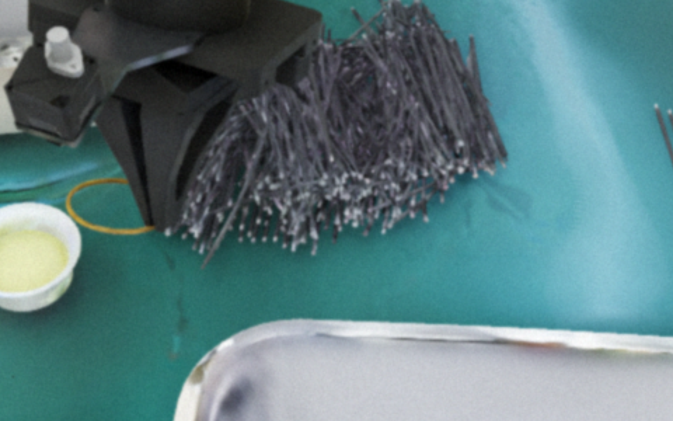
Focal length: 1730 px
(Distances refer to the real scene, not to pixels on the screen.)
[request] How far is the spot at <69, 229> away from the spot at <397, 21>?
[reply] 0.22 m
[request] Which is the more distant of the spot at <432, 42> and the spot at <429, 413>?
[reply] the spot at <432, 42>
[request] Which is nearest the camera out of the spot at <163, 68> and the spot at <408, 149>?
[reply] the spot at <163, 68>
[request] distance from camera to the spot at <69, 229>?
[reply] 0.81 m
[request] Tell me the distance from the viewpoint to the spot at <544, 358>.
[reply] 0.73 m
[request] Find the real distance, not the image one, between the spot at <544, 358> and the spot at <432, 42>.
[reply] 0.23 m
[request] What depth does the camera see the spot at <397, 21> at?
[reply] 0.91 m
